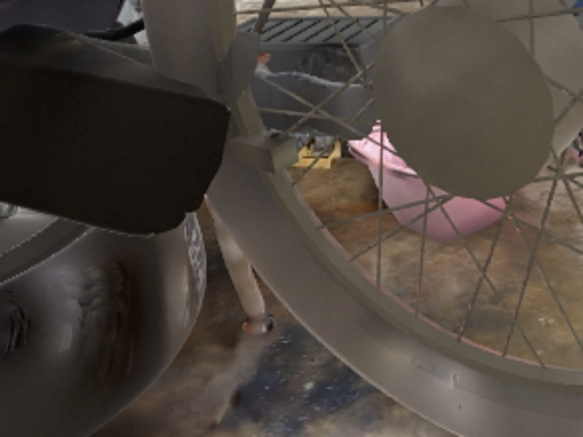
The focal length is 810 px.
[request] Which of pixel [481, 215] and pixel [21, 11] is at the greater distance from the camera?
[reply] When pixel [481, 215] and pixel [21, 11] are compared by camera distance, the farther is pixel [481, 215].
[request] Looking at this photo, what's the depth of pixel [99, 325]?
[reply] Pixel [99, 325] appears at a camera distance of 778 millimetres.
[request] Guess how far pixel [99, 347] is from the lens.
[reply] The estimated depth of pixel [99, 347] from the camera is 782 millimetres.
